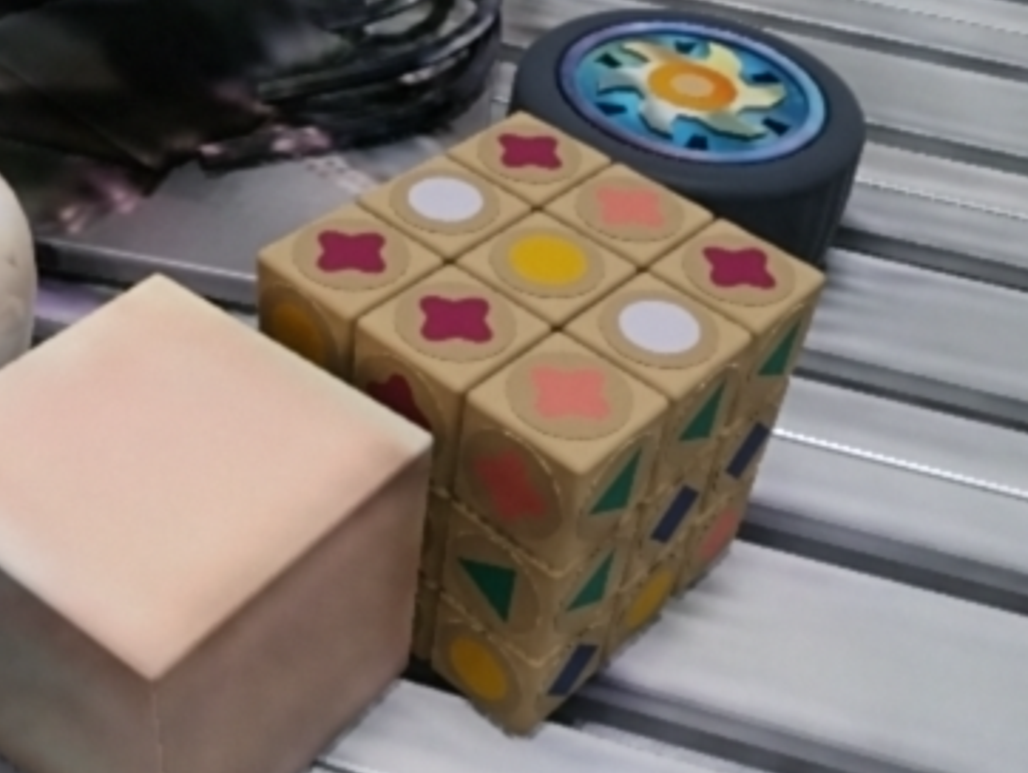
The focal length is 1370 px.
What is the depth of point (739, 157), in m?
0.248
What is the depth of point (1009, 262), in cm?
28.6
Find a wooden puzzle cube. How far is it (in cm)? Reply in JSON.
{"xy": [609, 331], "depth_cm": 17.1}
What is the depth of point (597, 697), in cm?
20.5
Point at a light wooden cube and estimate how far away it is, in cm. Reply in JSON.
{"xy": [120, 618], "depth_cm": 14.2}
